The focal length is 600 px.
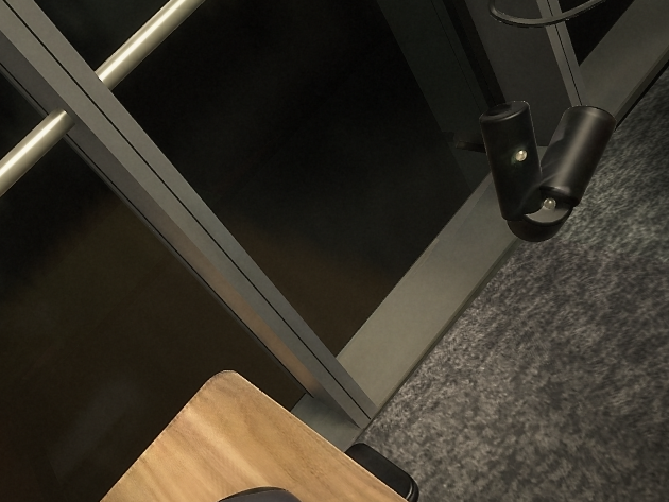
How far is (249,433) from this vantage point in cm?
47.4

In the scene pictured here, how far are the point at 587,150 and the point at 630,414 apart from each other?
0.948 meters

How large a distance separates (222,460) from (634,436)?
877 millimetres

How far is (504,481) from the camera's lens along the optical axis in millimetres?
1135

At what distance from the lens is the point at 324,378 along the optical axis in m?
1.256

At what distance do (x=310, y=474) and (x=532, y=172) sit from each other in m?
0.247

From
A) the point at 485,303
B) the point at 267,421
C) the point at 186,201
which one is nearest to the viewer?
the point at 267,421

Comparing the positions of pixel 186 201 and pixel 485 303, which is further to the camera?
pixel 485 303

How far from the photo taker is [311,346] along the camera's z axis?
3.991 ft

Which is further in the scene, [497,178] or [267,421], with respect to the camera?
[267,421]

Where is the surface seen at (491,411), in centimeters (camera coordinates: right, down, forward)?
(31.1, 32.7, 125.1)

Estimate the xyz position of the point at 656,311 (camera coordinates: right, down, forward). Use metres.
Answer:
(0.609, 0.120, 1.242)

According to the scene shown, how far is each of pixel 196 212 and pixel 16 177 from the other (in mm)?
285

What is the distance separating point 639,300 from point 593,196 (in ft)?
1.129

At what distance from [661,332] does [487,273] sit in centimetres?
40.2

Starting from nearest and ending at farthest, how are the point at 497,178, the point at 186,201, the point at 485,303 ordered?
the point at 497,178 → the point at 186,201 → the point at 485,303

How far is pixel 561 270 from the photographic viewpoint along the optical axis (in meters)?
1.423

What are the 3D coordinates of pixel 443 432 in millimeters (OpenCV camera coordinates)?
(221, 378, 1266)

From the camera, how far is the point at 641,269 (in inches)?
52.22

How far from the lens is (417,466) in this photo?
123.7cm

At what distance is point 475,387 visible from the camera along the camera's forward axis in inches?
51.49

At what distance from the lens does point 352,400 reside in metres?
1.321
